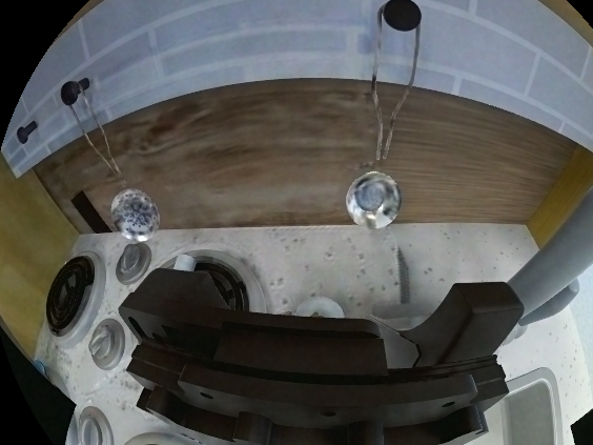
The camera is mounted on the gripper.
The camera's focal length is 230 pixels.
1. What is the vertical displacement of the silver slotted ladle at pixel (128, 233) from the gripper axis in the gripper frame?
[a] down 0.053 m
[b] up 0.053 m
b
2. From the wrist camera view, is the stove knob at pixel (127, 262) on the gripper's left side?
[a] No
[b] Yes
b
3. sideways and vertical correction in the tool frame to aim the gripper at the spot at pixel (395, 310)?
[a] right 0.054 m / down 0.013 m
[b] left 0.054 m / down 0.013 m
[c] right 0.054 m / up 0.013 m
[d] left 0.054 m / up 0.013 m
a
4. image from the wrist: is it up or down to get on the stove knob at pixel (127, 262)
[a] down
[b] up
b
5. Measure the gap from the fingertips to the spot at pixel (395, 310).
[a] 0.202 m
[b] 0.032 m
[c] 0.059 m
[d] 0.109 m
c
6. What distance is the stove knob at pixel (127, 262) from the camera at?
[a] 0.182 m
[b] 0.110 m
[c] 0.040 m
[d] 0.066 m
a
